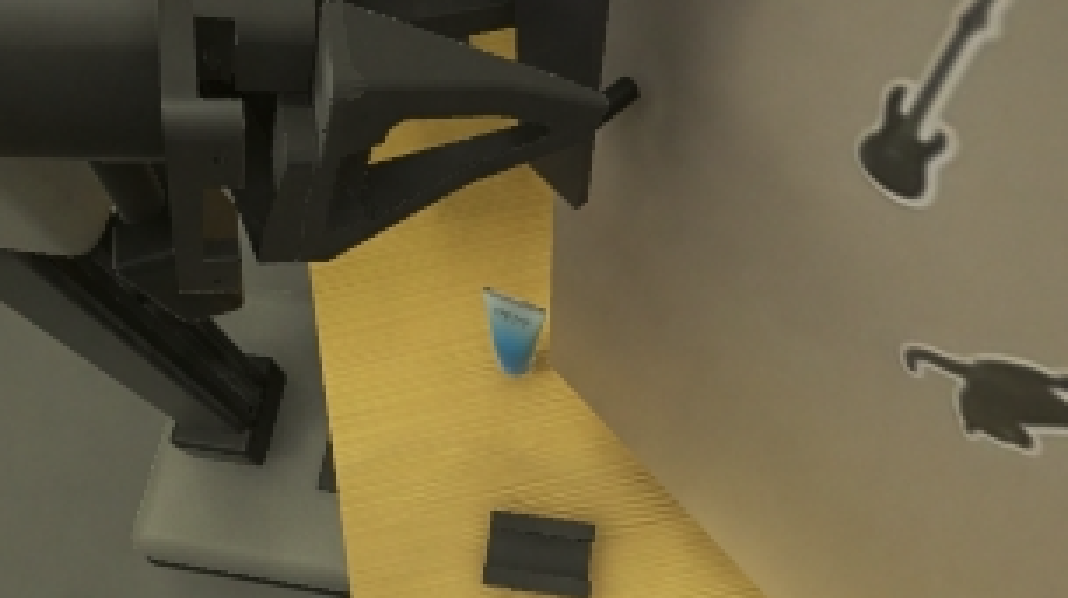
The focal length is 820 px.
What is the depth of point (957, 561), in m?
0.286
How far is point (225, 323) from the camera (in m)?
1.386
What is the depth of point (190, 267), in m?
0.176
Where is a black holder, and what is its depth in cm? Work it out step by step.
Location: (537, 557)
Edges: (486, 547), (587, 561)
Size in the image = sqrt((587 - 486)^2 + (561 - 547)^2) = 102 px
Physical size ≈ 8.1 cm
Depth = focal length * physical size / size in the image = 820 * 8.1 / 102 = 65.1 cm
